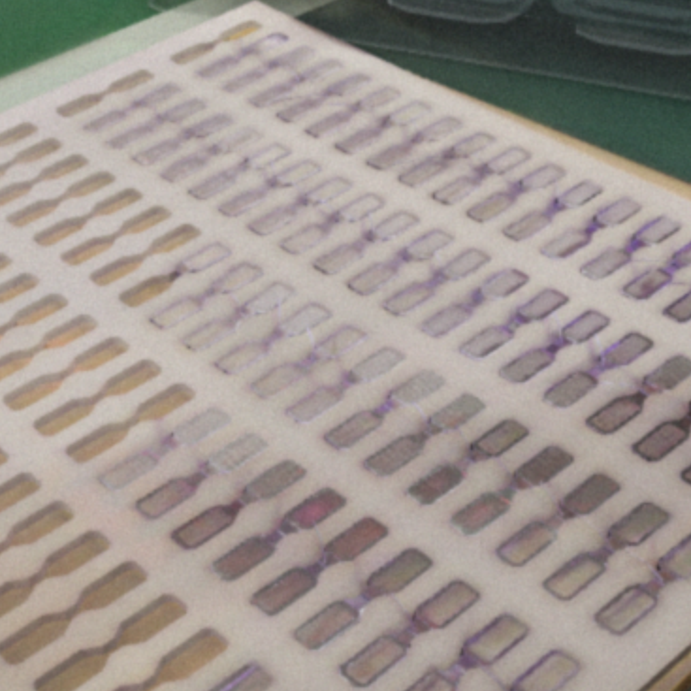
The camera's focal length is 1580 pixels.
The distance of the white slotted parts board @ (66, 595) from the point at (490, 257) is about 158 millimeters.
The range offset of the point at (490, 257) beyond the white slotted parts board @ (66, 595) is 87 millimeters.
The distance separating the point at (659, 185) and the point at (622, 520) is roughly 145 millimeters.
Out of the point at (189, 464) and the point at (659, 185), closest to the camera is the point at (189, 464).
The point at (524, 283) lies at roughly 433 millimeters from the camera.
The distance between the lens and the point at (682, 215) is 452 millimeters.
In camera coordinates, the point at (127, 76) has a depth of 544 millimeters.
